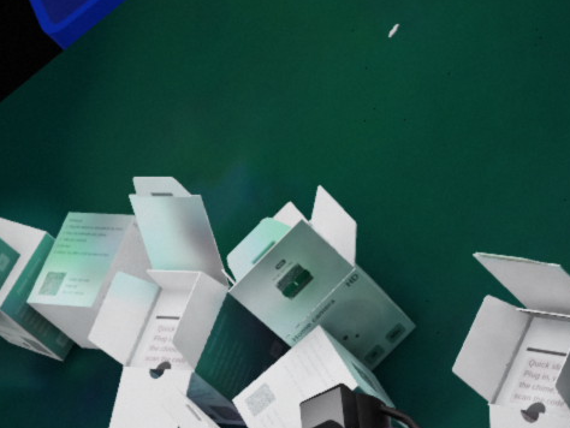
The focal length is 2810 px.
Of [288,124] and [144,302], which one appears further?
[288,124]

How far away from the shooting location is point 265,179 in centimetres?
266.9

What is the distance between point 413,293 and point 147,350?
0.789ft

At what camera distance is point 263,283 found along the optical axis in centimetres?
234.0

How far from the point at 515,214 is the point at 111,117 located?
0.564 meters

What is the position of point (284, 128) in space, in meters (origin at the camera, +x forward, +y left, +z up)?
(2.693, 0.001, 0.082)

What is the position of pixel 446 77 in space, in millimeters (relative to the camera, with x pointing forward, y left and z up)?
(2599, -149, 126)

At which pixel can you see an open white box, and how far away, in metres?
[526,369], 2.218 metres

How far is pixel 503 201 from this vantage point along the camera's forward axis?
2469 millimetres

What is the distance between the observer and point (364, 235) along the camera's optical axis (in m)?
2.548

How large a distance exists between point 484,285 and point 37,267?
463 mm

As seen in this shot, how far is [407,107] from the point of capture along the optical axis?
8.557 feet

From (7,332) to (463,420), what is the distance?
551 millimetres

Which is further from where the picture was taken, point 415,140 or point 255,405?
point 415,140

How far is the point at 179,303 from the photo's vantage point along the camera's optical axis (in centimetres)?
249.9

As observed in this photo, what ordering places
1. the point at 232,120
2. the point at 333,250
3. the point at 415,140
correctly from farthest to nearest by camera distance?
the point at 232,120
the point at 415,140
the point at 333,250

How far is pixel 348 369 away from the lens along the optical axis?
2.342 m

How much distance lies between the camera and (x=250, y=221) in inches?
104.24
